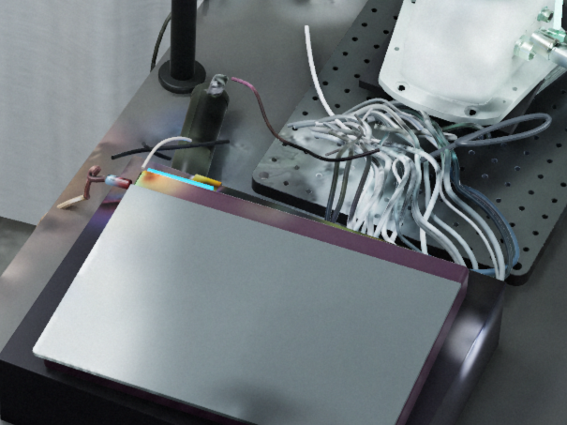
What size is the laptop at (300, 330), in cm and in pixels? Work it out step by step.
Physical size ~ 34.7 cm
Edge pixels: (84, 261), (429, 372)
Size in the image = sqrt((429 - 84)**2 + (372 - 261)**2) = 362 px
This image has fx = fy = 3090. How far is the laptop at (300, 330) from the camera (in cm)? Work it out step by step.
Depth = focal length * physical size / size in the image = 3090 * 34.7 / 362 = 296.2 cm
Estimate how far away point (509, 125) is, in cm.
319.6
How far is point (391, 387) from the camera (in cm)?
283.4
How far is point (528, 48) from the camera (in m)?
3.19
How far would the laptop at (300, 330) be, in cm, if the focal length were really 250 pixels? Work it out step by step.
Depth = focal length * physical size / size in the image = 250 * 34.7 / 362 = 24.0 cm
